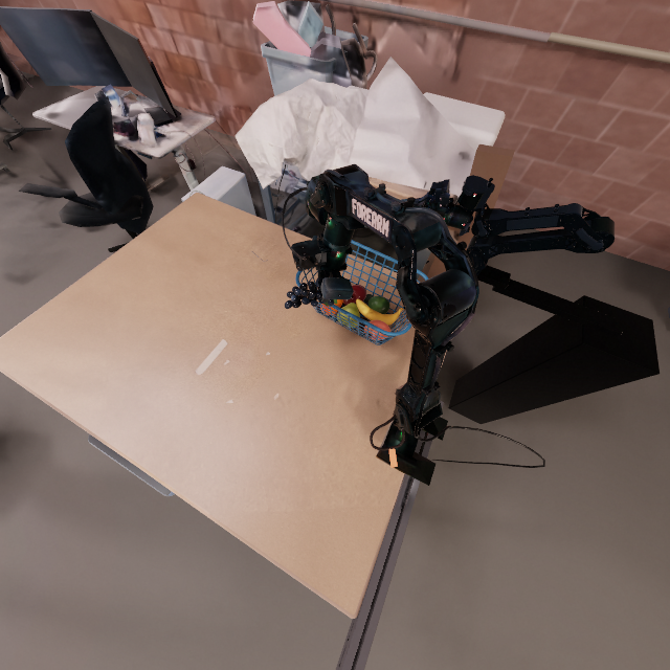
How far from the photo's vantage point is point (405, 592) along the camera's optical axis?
1227 mm

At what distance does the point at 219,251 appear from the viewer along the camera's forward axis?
96.2cm

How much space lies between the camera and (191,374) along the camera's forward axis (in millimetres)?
729

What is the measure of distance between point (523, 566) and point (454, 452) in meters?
0.585

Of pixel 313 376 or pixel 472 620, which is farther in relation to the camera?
pixel 472 620

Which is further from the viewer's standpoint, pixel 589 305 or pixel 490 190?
pixel 589 305

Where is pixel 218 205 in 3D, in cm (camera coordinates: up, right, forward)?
(56.4, -50.9, 108.9)

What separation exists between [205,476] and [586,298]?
132.4 centimetres

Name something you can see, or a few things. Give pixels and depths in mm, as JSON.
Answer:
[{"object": "blue plastic basket", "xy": [360, 320], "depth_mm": 634}, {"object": "black grapes", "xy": [314, 294], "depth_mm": 580}]

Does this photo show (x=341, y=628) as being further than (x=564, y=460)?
No

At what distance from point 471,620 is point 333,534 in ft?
4.196

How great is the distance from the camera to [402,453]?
559mm

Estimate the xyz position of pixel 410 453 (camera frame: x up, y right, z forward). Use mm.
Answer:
(-267, 170, 560)

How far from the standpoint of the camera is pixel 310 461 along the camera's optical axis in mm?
635

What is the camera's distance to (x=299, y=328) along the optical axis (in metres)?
0.816

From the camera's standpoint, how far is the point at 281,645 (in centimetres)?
112.7

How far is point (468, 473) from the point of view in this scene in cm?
148.2

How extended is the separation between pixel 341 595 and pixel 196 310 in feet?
2.775
